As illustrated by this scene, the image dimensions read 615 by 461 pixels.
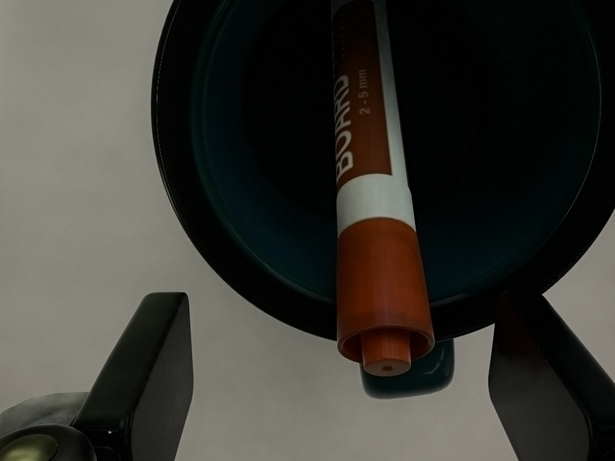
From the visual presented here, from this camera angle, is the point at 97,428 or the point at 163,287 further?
the point at 163,287

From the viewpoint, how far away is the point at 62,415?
74 millimetres

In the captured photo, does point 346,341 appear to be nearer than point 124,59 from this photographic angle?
Yes

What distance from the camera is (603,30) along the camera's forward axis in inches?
4.62

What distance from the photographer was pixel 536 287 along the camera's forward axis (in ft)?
0.43

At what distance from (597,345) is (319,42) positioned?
16.3 cm

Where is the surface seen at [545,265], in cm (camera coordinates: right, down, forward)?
(5.3, 0.8, 13.0)

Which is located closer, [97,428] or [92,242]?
[97,428]

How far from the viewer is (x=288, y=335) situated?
23.9 cm

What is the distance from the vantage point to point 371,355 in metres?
0.11

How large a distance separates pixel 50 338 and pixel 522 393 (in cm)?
20.6

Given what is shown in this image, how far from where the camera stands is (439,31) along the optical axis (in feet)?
0.64

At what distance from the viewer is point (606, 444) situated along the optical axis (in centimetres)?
6.7

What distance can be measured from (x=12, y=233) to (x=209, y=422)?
0.365 feet

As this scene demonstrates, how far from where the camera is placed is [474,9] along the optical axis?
17.7 cm

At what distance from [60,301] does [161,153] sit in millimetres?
139

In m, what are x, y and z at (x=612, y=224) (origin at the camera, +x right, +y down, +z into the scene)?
(0.117, -0.002, 0.224)
